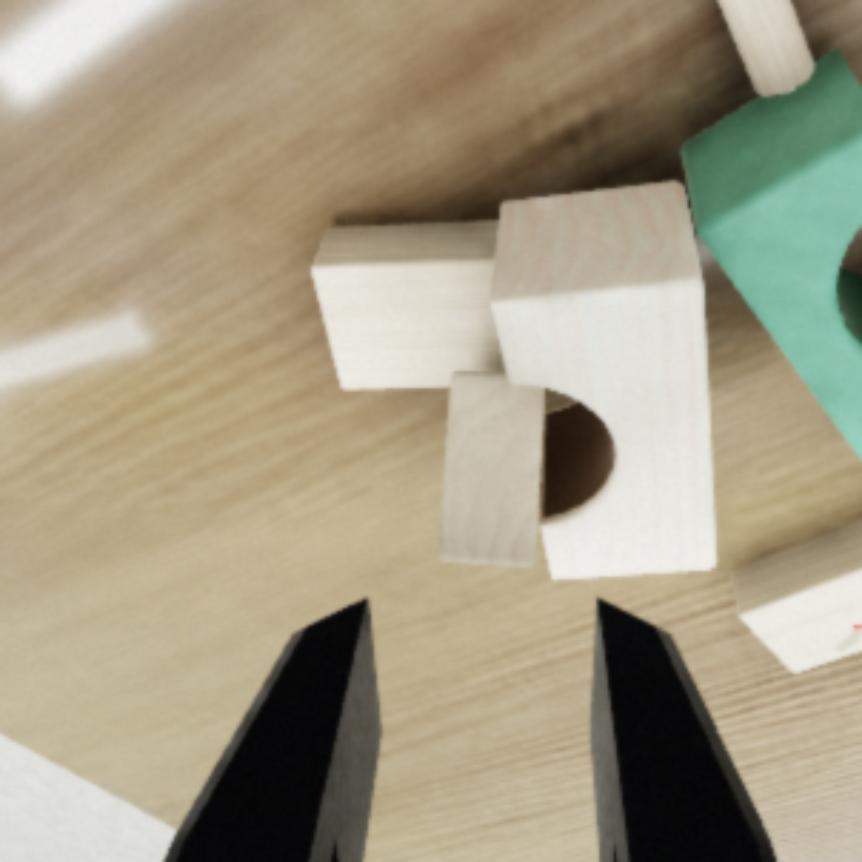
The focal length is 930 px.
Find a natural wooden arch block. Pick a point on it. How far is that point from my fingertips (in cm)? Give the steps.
Where the fingertips would meet: at (484, 667), depth: about 12.4 cm
Natural wooden arch block: at (632, 443), depth: about 13.9 cm
Forward = object depth - fingertip depth = 13.9 - 12.4 = 1.5 cm
Right of the fingertips: about 2.2 cm
Down from the fingertips: about -2.8 cm
Total distance = sqrt(forward^2 + right^2 + down^2) = sqrt(1.5^2 + 2.2^2 + (-2.8)^2) = 3.9 cm
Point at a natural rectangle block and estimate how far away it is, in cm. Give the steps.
Location: (495, 535)
Opposite edges: (486, 564), (497, 373)
Size in pixels = sqrt((497 - 486)^2 + (564 - 373)^2) = 191 px
Physical size: about 2.7 cm
Depth = focal length * physical size / size in pixels = 930 * 2.7 / 191 = 13.1 cm
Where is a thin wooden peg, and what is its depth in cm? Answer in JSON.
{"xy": [777, 69], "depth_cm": 13.6}
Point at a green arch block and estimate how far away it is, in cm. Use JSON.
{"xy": [800, 184], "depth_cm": 12.6}
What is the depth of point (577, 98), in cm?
15.1
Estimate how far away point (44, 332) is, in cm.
18.7
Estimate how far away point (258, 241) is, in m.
0.17
